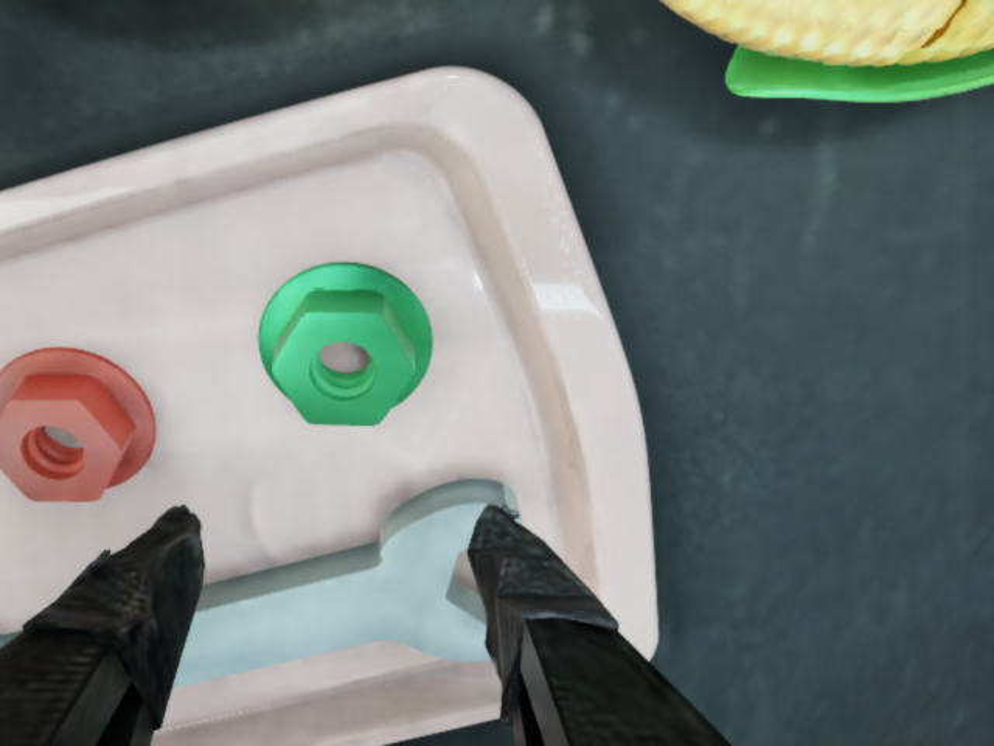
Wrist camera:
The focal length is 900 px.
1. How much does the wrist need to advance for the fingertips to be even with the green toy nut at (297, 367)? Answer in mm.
36
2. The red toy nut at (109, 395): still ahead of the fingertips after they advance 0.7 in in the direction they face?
yes
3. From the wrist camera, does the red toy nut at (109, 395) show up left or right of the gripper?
left
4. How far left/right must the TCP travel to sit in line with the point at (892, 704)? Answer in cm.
right 13.7
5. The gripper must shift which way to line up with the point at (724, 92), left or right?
right
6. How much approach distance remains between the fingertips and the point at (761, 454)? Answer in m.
0.045
